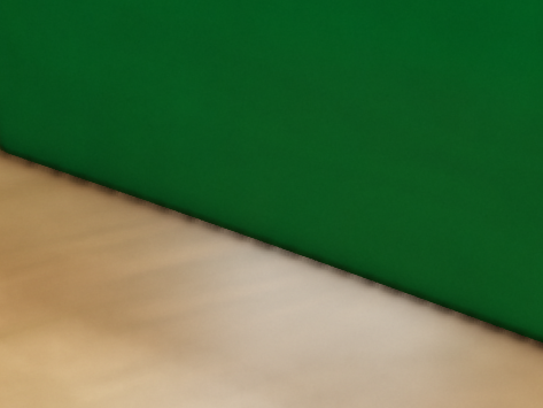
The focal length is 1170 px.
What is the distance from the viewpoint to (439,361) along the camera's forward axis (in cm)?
31.6

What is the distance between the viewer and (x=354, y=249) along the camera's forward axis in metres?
0.354

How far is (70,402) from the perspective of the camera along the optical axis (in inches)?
11.01

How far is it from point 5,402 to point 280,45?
0.131 meters

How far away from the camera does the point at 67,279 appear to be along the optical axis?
33.9cm

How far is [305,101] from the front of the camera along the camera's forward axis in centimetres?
34.5

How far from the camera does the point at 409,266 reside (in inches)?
13.56

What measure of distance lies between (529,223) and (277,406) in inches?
3.47

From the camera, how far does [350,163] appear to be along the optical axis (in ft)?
1.128

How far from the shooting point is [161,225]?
0.381 m

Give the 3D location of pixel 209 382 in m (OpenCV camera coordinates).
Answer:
(-0.016, 0.045, 0.294)

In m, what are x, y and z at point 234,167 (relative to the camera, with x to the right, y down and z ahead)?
(-0.011, -0.011, 0.368)

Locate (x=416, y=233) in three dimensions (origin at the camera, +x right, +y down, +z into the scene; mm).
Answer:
(42, 9, 339)

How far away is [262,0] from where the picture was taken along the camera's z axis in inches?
13.43

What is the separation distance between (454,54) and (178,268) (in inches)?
4.14

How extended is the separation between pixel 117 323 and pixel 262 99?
0.082m

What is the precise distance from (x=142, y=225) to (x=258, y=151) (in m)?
0.048
